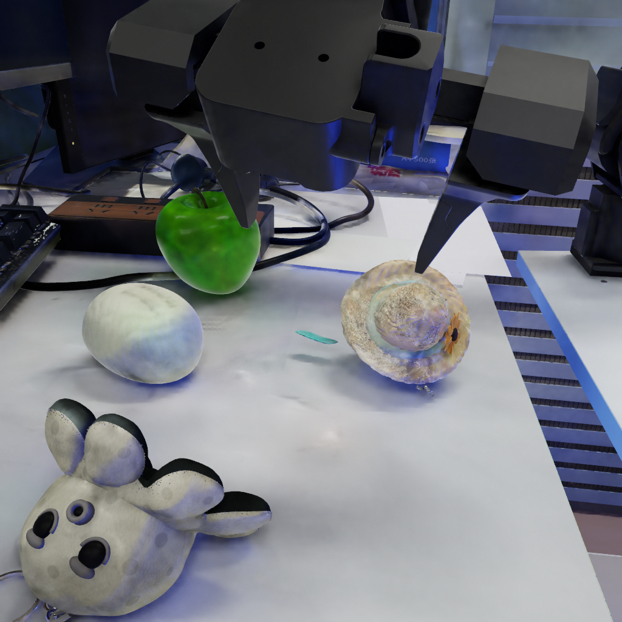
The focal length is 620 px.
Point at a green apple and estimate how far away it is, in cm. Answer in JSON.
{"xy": [211, 249], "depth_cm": 44.3}
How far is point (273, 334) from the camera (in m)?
0.42
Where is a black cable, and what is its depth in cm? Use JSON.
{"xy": [271, 240], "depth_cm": 56.8}
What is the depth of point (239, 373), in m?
0.38
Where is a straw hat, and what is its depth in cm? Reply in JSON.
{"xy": [421, 348], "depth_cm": 34.3}
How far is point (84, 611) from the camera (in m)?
0.21
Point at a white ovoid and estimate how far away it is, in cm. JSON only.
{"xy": [117, 325], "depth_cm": 34.0}
